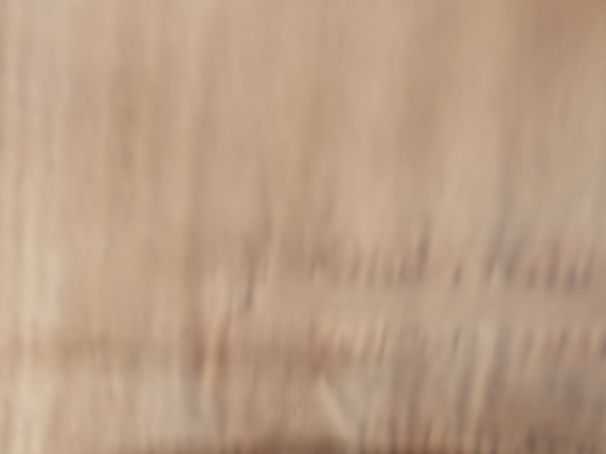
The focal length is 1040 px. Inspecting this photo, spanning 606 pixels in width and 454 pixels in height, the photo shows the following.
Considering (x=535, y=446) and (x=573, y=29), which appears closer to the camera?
(x=573, y=29)

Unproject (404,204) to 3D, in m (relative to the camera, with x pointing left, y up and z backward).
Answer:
(-0.020, 0.004, -0.211)

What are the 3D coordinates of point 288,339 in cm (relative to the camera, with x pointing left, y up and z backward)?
(0.3, -2.4, -21.9)

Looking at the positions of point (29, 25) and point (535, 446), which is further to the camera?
point (535, 446)

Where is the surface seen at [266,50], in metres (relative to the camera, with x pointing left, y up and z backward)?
(0.007, 0.034, -0.201)

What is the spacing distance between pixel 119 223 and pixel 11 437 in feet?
0.181

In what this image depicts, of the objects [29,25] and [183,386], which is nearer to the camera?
[29,25]

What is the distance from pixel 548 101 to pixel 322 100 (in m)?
0.044

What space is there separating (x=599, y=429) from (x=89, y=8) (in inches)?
5.48

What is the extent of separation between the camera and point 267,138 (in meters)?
0.206

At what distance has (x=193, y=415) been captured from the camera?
0.732ft

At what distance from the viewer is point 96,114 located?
0.666 feet

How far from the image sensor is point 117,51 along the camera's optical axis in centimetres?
19.9

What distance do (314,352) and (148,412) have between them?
3.8cm

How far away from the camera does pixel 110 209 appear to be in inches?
8.21

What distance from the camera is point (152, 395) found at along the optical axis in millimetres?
221

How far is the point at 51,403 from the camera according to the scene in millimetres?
221

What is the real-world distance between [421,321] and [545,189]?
37mm

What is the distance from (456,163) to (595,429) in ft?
0.225

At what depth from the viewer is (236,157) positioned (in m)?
0.207

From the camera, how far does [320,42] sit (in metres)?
0.201
